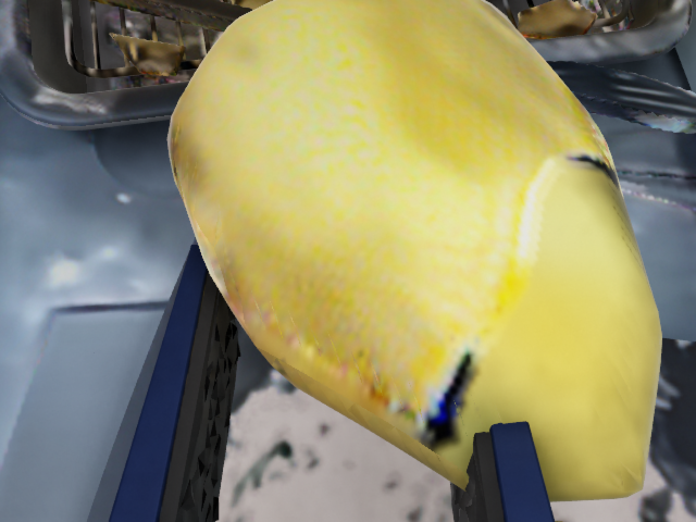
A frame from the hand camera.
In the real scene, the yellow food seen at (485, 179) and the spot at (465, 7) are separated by 3.5 cm, point to point.
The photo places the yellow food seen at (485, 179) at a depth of 10.9 cm.
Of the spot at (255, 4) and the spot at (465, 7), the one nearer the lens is the spot at (465, 7).
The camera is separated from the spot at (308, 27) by 11.5 cm.
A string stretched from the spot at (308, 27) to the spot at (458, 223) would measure 3.9 cm.
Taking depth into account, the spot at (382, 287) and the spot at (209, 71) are 4.4 cm apart.
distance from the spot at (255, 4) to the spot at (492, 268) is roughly 23.0 cm
